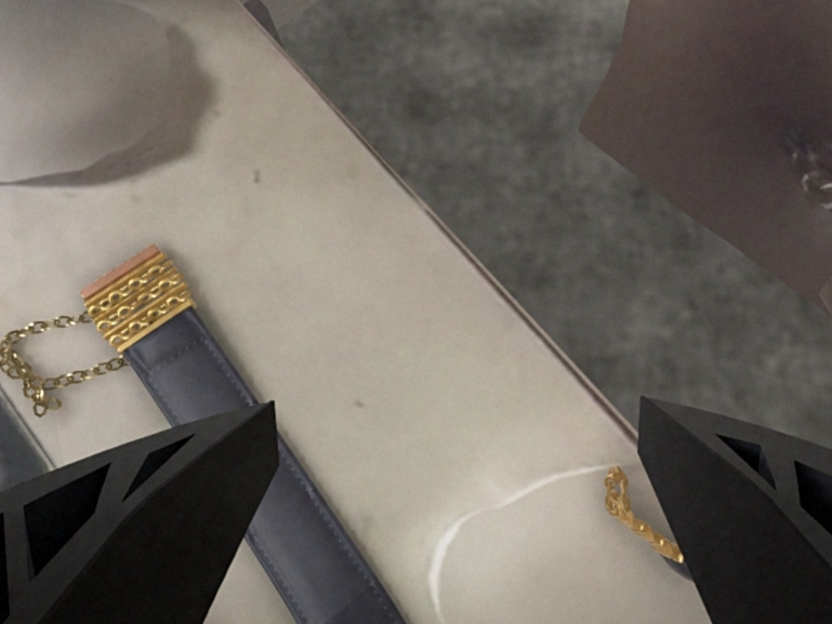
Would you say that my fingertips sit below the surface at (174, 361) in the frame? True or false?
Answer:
True
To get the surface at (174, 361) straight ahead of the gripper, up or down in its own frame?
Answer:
Down
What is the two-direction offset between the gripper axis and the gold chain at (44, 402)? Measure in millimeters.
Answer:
Left: 169 millimeters and down: 76 millimeters
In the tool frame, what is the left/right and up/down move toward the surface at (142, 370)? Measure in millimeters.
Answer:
Left: 130 millimeters and down: 64 millimeters
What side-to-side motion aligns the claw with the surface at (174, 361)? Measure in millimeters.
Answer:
Left: 117 millimeters
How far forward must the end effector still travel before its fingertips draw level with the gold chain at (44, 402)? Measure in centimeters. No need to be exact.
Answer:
17 centimeters
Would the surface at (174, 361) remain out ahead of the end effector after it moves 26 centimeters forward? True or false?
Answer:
False
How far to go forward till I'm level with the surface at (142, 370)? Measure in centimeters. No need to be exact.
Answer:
18 centimeters
